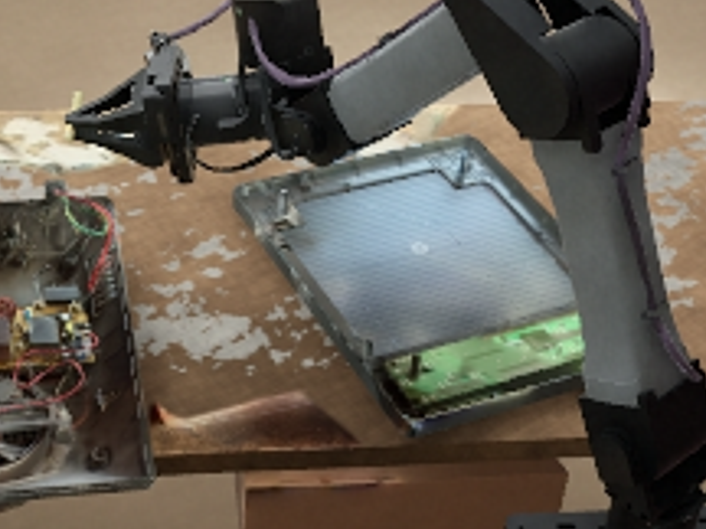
- The dark-framed casing cover at (485, 285) is how far from the camera (m)?
- Around 1.53 m.
- How much farther than the point at (459, 57) is the point at (397, 158) from the camera (m)?
- The point at (397, 158) is 0.52 m farther back.
- how far away is the point at (459, 57) from the point at (400, 207)
Report lengths in m.
- Close to 0.48 m.
- At what distance from the camera does the point at (436, 321) appear (m)?
- Estimated at 1.48 m.
- closer to camera: the point at (102, 138) or the point at (344, 177)?
- The closer one is the point at (102, 138).
- Please report the distance between the lens and the point at (380, 292). Report lengths in m.
- Estimated at 1.51 m.
